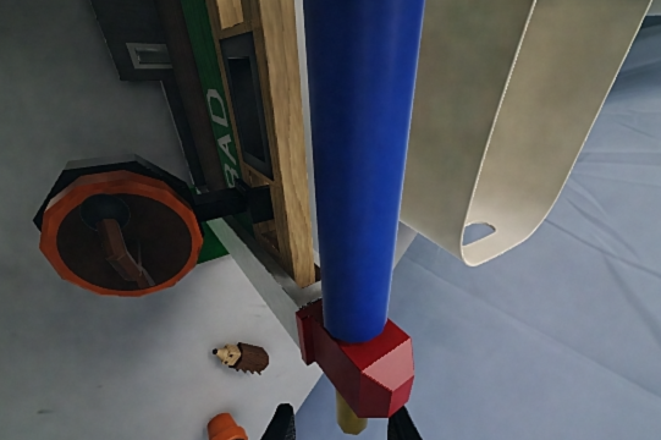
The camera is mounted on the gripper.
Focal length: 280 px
**Question:** Shift the hand to face the pot holder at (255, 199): how much over and up or down? Give it in cm. Positive means left and up.
**Answer:** 3.8, 9.2

**Question:** I need the approach-axis distance from the fingertips to the fence at (121, 20). Give it in cm.
**Answer:** 10.0

**Question:** which one closer to gripper, the plank or the surface at (523, 31)?
**Answer:** plank

**Question:** Aligning with the fence at (121, 20). Lateral correction? Vertical correction? Give it in cm. Count left and up as positive.
**Answer:** 12.0, 18.0

